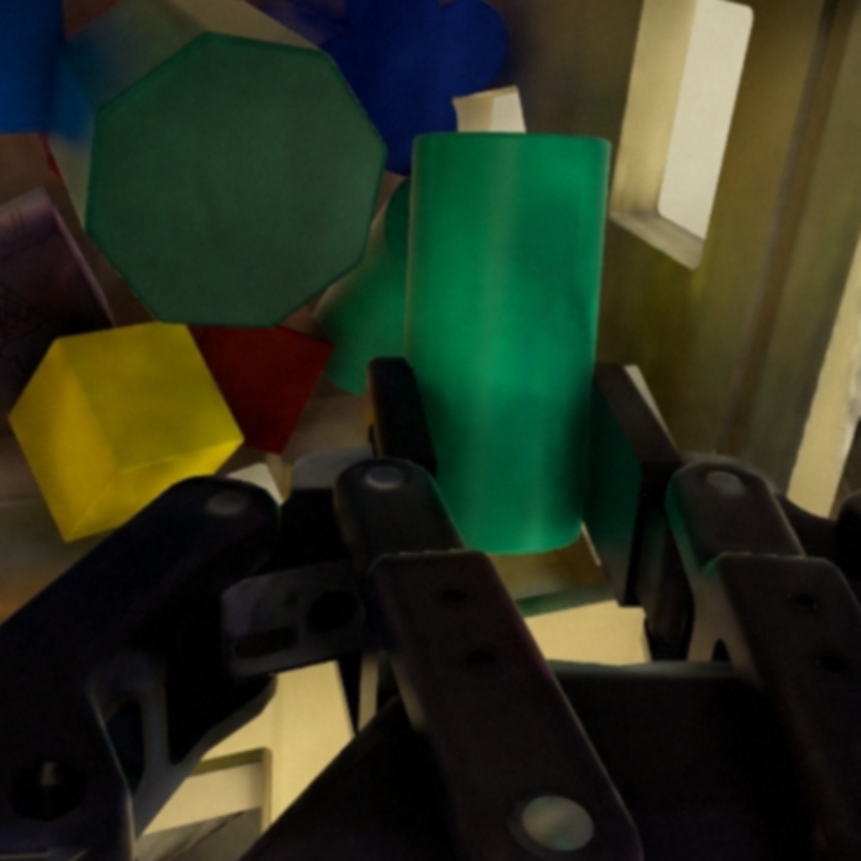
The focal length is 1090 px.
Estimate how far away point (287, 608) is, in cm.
12.3
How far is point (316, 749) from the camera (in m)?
0.166
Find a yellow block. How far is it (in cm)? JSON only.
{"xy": [118, 435], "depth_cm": 19.8}
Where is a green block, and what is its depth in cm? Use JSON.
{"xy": [507, 401], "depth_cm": 15.4}
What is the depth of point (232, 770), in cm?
17.0
